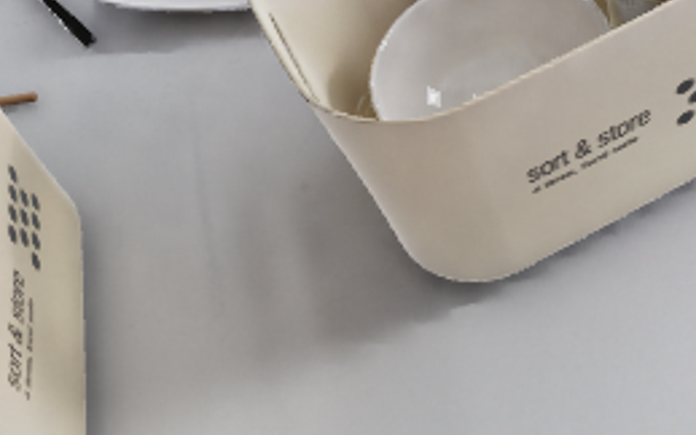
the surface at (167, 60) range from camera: 66.1 cm
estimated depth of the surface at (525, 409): 47.8 cm
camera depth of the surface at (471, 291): 51.6 cm
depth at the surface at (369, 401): 50.2 cm
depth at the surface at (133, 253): 58.9 cm
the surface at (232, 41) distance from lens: 65.3 cm
